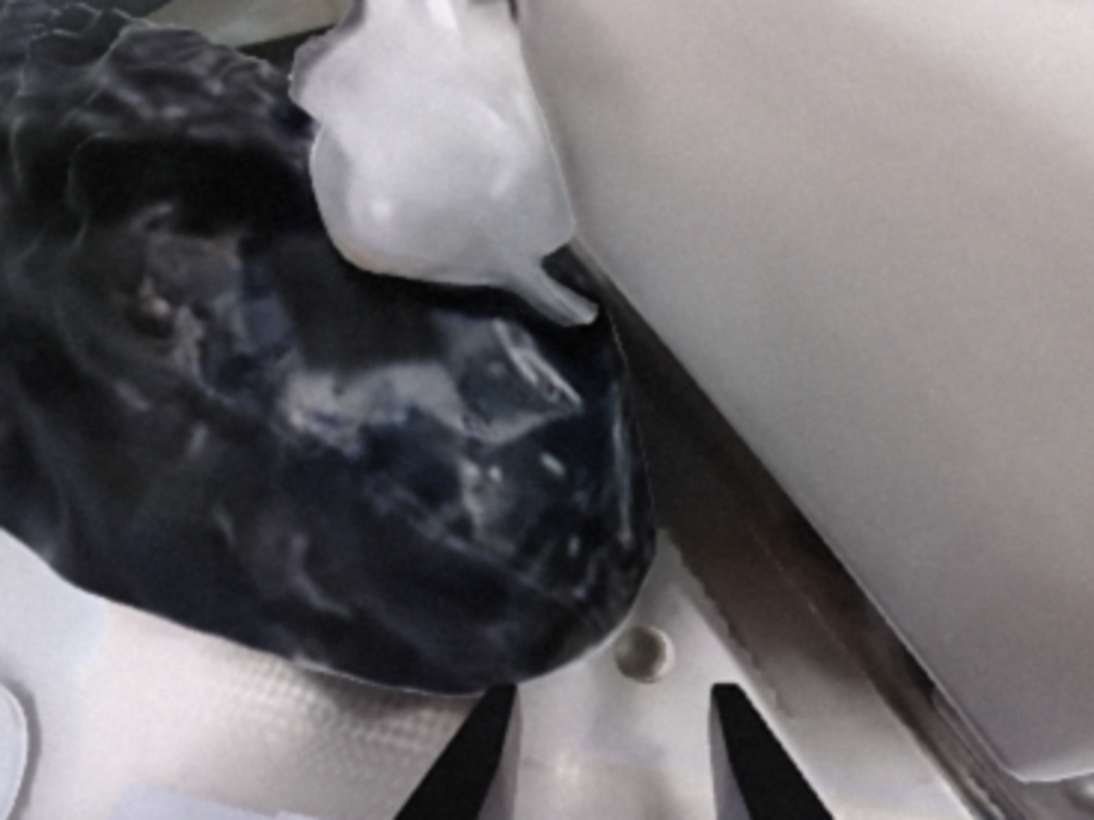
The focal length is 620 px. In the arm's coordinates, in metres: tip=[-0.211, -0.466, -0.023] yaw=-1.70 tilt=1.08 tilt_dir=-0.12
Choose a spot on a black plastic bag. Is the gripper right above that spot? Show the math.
Black plastic bag: at (43, 209)
Spot straight below the gripper: (618, 755)
Gap right in the image ≈ -0.137 m
Gap up in the image ≈ 0.108 m
Image right, in the arm's axes = (cos(yaw), sin(yaw)) = (cos(-1.70), sin(-1.70)) = (-0.129, -0.992)
Image up, in the arm's axes = (-sin(yaw), cos(yaw)) = (0.992, -0.129)
Move = gap right × image right + gap up × image up = -0.137 × (-0.129, -0.992) + 0.108 × (0.992, -0.129) = (0.125, 0.122) m
Target = tip + move = (-0.211, -0.466) + (0.125, 0.122) = (-0.086, -0.344) m
Distance to move = √(0.125² + 0.122²) = 0.175 m
Lined up (within 0.02 m)? 0.175 ≥ 0.02, so no
